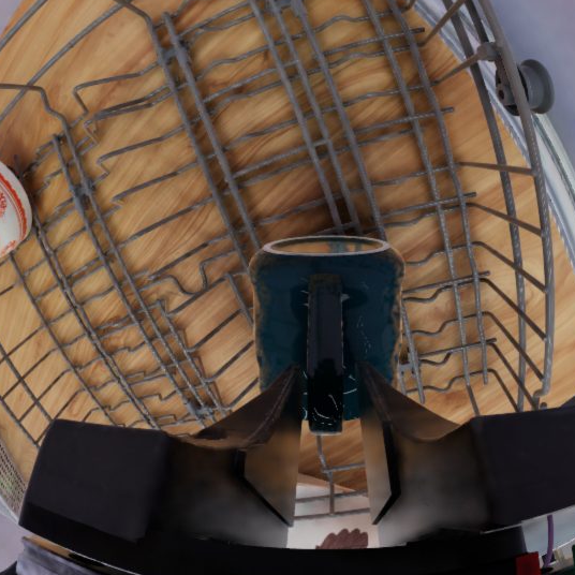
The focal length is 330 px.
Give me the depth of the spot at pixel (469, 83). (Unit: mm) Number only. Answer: 174
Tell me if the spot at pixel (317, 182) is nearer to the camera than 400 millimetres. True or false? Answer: true
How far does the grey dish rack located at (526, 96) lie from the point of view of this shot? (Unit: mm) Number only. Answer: 99
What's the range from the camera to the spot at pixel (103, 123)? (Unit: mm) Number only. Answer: 217
